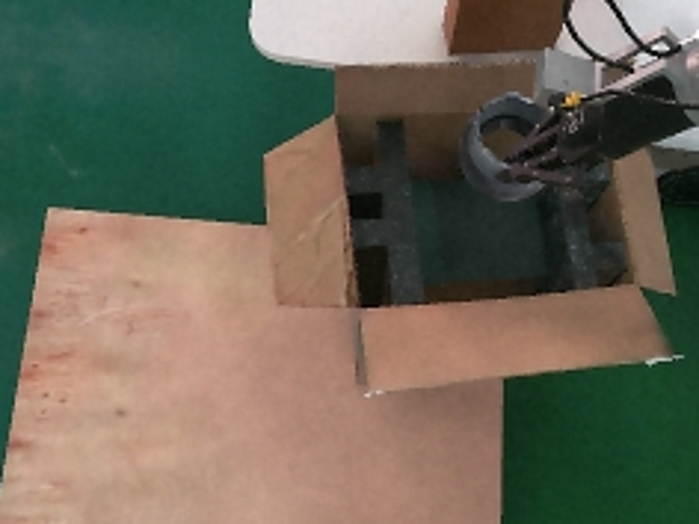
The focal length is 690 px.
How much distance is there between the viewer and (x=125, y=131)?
1875 mm

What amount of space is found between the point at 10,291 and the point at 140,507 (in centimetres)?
62.5

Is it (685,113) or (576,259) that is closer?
(685,113)

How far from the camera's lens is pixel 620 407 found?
1611 mm

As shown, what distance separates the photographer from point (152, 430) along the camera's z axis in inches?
57.62

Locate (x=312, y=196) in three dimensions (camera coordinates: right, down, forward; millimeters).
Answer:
(-41, -85, 1013)

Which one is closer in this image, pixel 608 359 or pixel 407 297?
pixel 608 359

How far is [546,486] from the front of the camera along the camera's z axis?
61.05 inches

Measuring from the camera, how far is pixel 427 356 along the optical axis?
33.60 inches

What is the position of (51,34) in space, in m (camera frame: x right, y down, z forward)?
(-0.696, -0.539, 1.965)

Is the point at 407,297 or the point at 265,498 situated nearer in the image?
the point at 407,297

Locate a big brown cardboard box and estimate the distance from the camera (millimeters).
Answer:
(389, 336), 887 millimeters

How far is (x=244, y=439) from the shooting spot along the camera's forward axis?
1452mm

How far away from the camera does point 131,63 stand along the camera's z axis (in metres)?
1.94

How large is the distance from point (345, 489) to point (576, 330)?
0.73 meters

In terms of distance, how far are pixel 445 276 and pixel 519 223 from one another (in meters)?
0.15

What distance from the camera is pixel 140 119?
188.6cm

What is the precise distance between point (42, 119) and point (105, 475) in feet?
2.97
